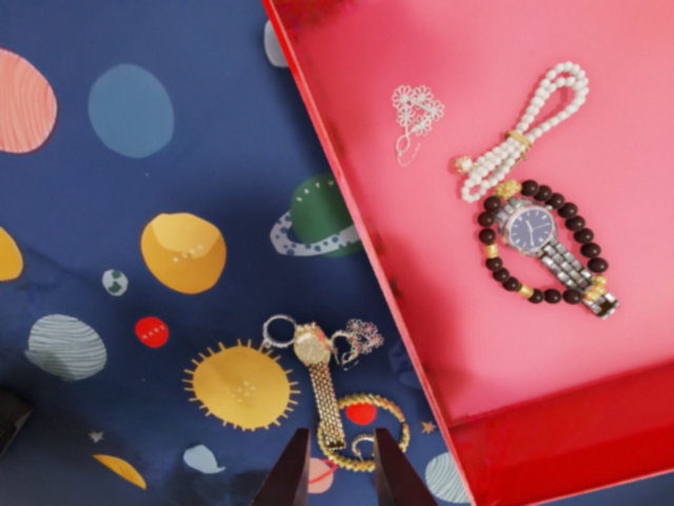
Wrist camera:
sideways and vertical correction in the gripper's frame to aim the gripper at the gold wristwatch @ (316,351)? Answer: To center the gold wristwatch @ (316,351) on the tool axis, the gripper moves 0.5 in to the left and 0.5 in down.
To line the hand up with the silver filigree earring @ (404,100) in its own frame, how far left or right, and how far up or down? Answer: To line the gripper up with the silver filigree earring @ (404,100) in its own frame, it should move 1.1 in to the right and 4.6 in up.
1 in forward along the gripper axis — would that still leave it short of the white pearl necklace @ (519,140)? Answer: yep
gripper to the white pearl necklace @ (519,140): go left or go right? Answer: right
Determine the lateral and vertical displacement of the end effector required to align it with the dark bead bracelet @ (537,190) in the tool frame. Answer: Move the gripper 3.6 in to the right and 3.1 in up.
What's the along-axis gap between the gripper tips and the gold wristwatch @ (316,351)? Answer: 2.7 in forward.
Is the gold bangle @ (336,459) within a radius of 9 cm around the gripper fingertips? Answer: nope
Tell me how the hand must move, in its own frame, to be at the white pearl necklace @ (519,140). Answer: The hand-frame displacement from the fingertips to the white pearl necklace @ (519,140) is 3.1 in to the right, 3.9 in up and 2.4 in forward.
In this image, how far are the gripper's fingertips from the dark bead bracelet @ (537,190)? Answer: About 5.3 in.
